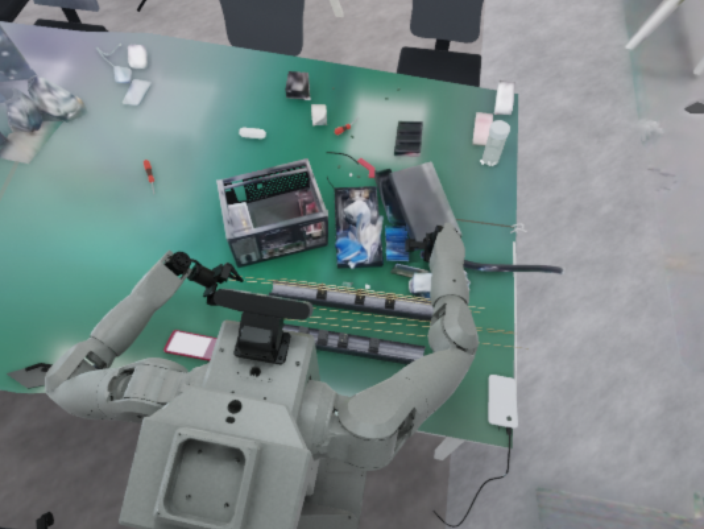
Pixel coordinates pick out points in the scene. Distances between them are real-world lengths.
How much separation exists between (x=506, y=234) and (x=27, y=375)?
5.745ft

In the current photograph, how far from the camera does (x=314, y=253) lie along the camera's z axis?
1855mm

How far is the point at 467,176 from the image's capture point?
6.712 feet

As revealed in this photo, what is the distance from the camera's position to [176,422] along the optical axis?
78.2 centimetres

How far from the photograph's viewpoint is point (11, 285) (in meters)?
1.769

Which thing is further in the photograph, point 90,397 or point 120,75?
point 120,75

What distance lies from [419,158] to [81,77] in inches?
64.90

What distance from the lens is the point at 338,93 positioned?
7.472 ft

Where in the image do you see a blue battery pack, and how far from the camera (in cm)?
[398,238], 186.5 cm

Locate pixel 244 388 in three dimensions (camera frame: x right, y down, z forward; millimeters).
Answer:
(-194, 224, 895)

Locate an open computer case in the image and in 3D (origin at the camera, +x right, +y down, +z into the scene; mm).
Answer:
(251, 235), at (-346, -100, 1702)

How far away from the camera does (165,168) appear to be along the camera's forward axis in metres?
2.050

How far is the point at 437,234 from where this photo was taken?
5.297 feet

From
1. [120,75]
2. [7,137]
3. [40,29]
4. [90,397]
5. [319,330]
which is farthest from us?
[40,29]

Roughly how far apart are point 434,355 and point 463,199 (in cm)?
97.6

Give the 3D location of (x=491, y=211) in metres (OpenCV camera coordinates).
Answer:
(0.536, -0.203, 1.960)

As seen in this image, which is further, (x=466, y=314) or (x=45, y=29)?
(x=45, y=29)

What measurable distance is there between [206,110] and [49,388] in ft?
4.661

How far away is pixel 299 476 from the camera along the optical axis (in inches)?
29.53
